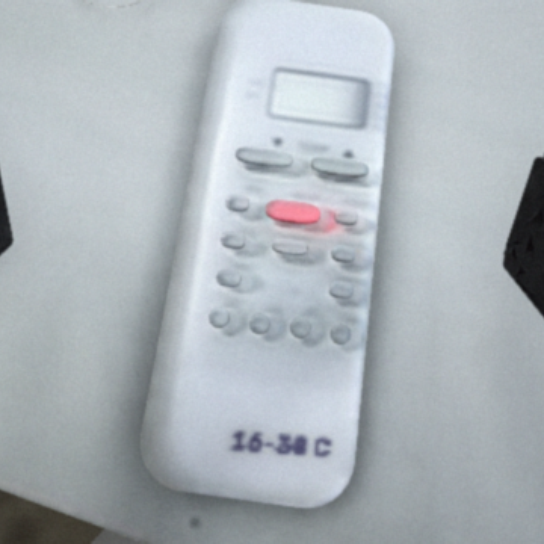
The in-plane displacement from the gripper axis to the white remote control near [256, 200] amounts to 0.3cm left and 1.4cm down.
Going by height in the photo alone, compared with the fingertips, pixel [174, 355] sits lower.
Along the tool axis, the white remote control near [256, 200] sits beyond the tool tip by 3.6cm.
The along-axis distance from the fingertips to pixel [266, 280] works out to 2.2cm.
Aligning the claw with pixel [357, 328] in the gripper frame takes 2.2cm right and 4.0cm down.
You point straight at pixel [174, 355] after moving 2.2cm left and 4.3cm down.
